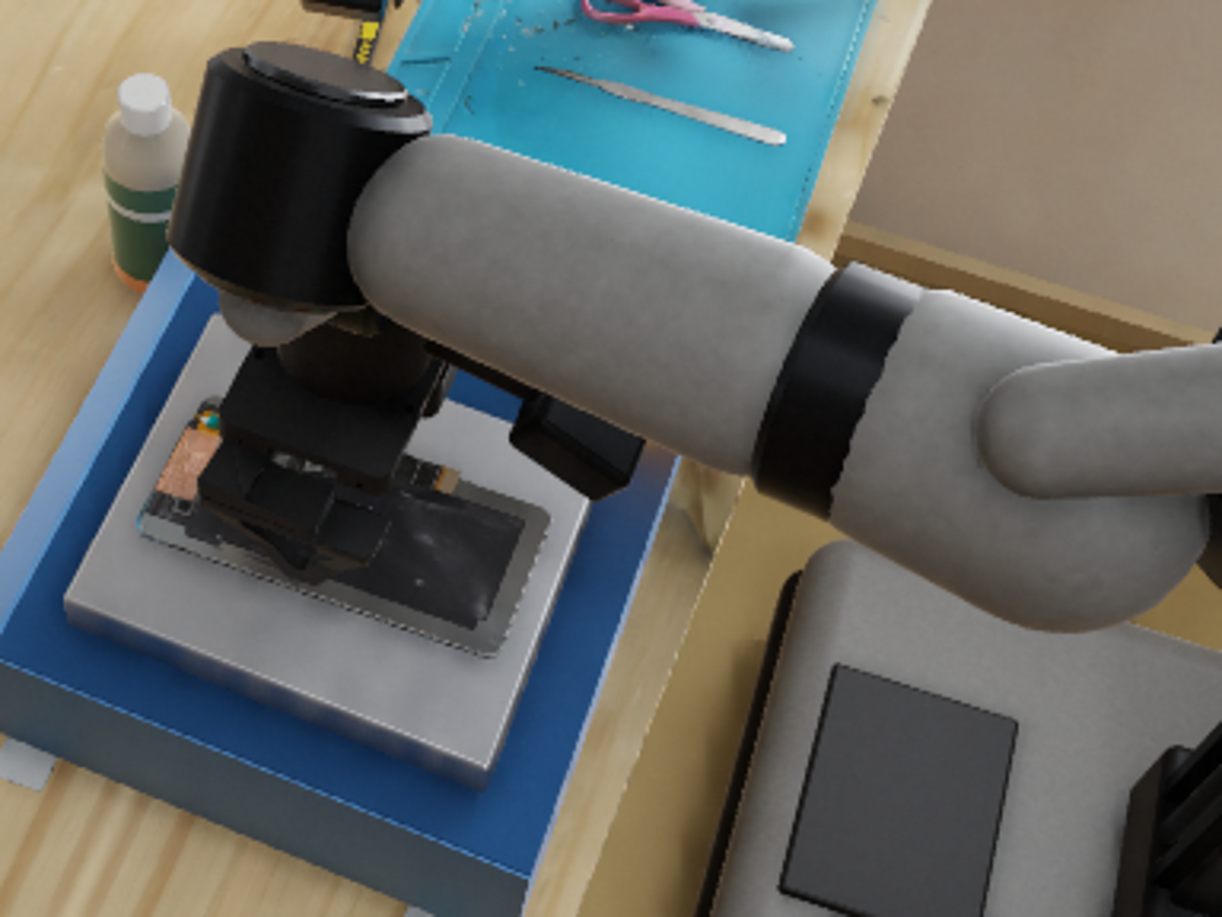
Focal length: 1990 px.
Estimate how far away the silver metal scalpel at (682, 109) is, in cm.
110.4
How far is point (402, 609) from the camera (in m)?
0.80
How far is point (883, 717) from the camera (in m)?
1.55
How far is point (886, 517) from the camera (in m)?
0.48
